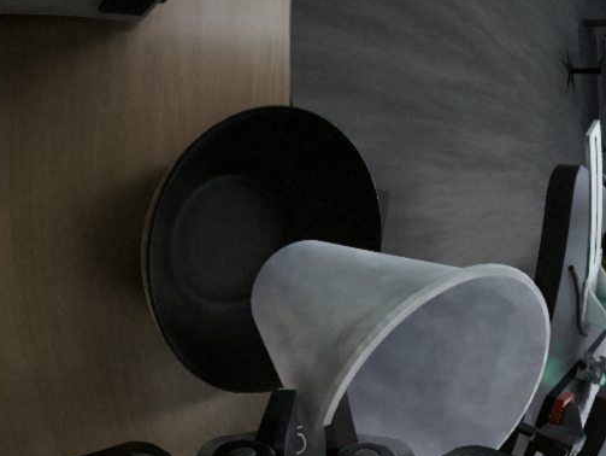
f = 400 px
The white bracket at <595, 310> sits 10.7in from the camera.
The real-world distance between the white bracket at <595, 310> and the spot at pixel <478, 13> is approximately 69.9in.
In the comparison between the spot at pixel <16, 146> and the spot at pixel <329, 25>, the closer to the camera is the spot at pixel <16, 146>.
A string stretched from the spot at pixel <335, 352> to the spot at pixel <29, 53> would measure 9.0in.
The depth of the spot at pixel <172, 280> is 9.9in.
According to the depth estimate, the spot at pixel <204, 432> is 11.3in from the camera.
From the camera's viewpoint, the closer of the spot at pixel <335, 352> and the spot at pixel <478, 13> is the spot at pixel <335, 352>.
